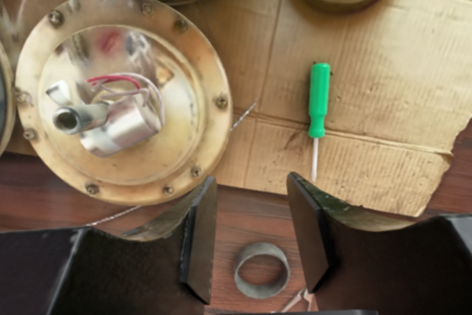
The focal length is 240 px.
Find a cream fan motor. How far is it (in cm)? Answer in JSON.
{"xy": [158, 94], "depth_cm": 15.4}
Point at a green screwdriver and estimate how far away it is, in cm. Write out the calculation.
Location: (317, 107)
Opposite edges: (314, 181), (320, 63)
Apparent size = √((320 - 314)² + (181 - 63)²) = 118 px
True size ≈ 12.5 cm
Depth = focal length × true size / apparent size = 240 × 12.5 / 118 = 25.4 cm
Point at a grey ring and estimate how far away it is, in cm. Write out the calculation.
Location: (266, 290)
Opposite edges: (233, 270), (290, 270)
Apparent size = 290 - 233 = 57 px
True size ≈ 7.0 cm
Depth = focal length × true size / apparent size = 240 × 7.0 / 57 = 29.5 cm
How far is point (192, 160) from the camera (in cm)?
22.9
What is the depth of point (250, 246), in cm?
30.7
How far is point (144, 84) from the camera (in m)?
0.185
